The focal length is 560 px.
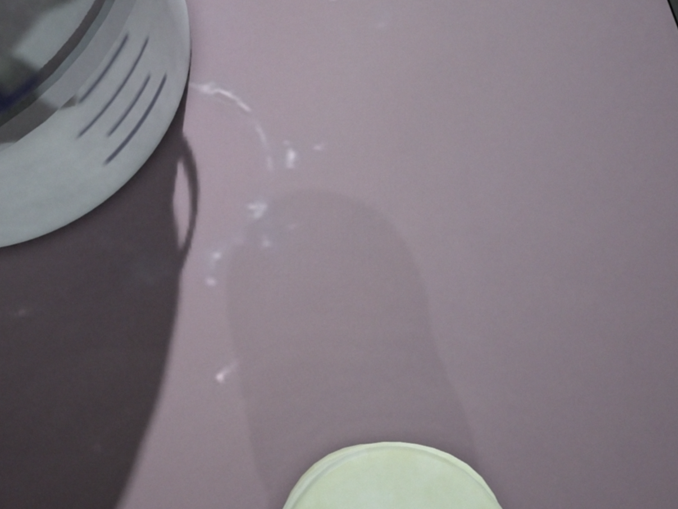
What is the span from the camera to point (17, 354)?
0.210 meters

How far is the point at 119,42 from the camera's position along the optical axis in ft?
0.558

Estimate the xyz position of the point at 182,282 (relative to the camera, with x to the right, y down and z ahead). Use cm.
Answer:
(-6.1, 1.1, 21.7)

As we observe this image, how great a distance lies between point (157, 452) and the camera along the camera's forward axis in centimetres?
20.2

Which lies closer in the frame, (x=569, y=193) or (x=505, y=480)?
(x=505, y=480)

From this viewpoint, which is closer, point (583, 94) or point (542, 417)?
point (542, 417)

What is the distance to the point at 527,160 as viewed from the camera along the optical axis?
22.7 cm

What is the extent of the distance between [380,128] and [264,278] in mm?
78

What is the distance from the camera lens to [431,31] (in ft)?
0.791

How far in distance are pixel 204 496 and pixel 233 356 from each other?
5.0cm

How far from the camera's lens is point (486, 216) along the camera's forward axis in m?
0.222

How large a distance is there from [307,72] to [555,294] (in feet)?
0.445

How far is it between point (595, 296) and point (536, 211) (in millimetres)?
39

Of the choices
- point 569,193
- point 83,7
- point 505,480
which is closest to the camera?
point 83,7

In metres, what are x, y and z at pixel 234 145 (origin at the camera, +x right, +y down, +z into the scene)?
(-0.043, -0.045, 0.229)

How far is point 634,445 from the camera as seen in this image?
0.202 meters

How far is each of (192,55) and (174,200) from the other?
0.065 meters

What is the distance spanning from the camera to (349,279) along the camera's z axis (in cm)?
21.6

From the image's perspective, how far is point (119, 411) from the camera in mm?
205

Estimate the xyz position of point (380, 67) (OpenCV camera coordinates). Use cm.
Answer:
(1.7, -7.9, 23.7)

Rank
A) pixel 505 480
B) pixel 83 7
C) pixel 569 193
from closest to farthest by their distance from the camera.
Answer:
pixel 83 7, pixel 505 480, pixel 569 193

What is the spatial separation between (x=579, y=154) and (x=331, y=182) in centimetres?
10.2

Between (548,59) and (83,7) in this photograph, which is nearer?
(83,7)
